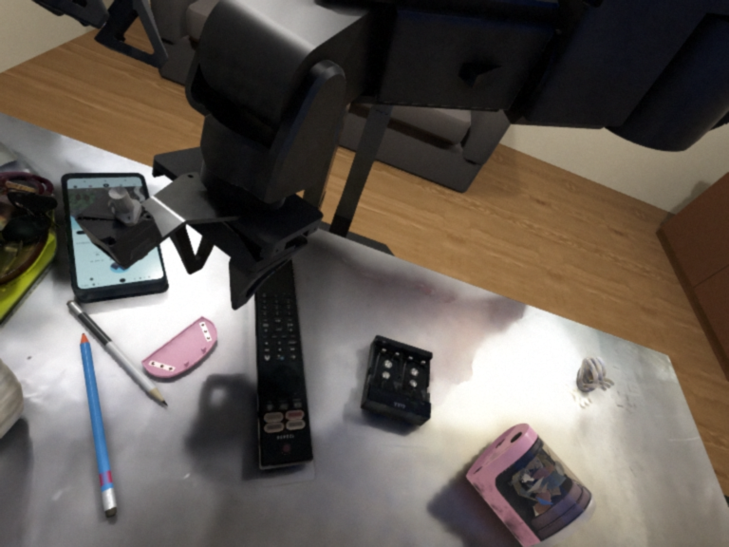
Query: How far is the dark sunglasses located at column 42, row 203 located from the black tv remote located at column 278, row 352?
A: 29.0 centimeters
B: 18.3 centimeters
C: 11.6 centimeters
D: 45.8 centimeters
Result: A
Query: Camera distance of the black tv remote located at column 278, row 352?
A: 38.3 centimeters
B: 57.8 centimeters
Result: A
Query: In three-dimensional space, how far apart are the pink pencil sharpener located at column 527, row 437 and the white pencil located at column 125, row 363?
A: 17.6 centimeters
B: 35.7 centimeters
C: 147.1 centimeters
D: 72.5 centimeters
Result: B
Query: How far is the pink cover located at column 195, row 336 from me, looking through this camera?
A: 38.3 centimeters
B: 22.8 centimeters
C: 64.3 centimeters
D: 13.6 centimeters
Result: A
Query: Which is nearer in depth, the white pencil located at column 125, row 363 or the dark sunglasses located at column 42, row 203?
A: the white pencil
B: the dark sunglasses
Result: A
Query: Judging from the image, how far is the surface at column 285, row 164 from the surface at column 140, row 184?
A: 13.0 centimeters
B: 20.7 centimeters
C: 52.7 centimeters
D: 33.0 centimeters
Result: D
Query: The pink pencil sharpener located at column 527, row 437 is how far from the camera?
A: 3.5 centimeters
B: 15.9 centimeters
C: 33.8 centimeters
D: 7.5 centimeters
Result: C
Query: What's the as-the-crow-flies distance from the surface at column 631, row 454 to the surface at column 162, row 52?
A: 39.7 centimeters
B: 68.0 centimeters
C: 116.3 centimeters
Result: B
